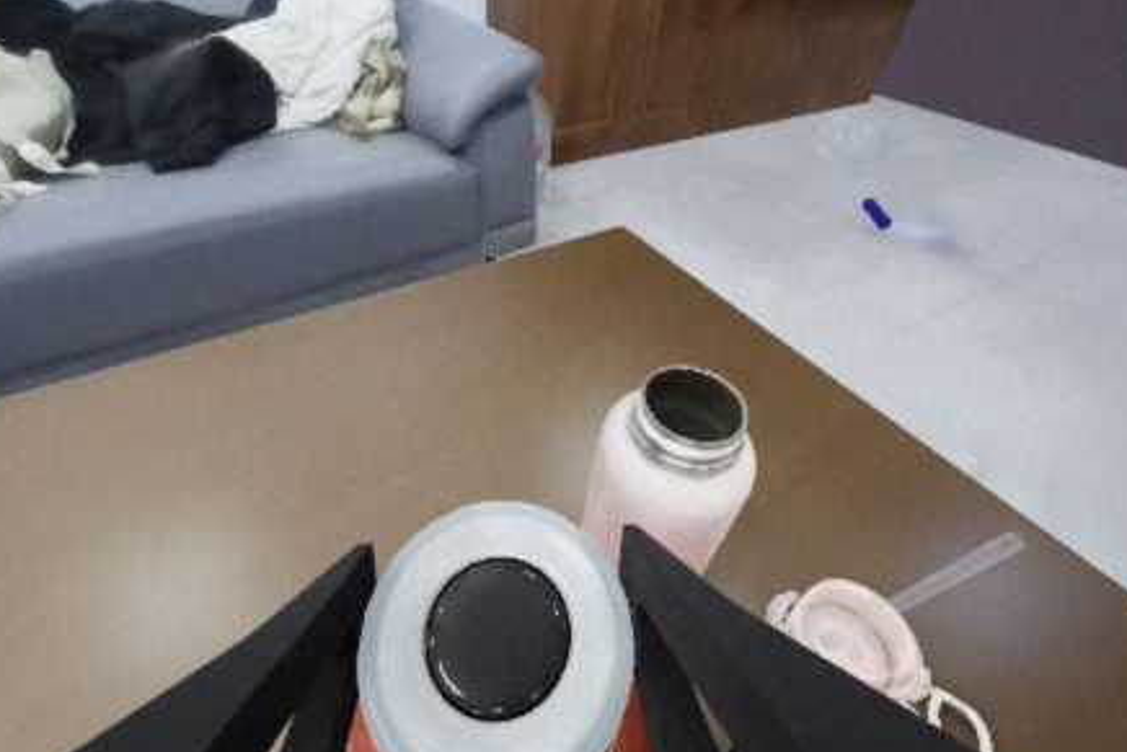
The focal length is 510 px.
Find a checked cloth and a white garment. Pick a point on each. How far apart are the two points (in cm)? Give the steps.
Checked cloth: pixel (383, 94), depth ~ 113.2 cm
White garment: pixel (308, 78), depth ~ 113.5 cm
Offset across the image ~ 17.2 cm
Depth offset = 113.5 - 113.2 = 0.3 cm
Distance = sqrt(offset across the image**2 + depth offset**2) = sqrt(17.2**2 + 0.3**2) = 17.2 cm
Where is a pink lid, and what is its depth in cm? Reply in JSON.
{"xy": [818, 624], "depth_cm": 32.8}
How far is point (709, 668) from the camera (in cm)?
6.3
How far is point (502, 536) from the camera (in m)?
0.11
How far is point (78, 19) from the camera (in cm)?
95.4
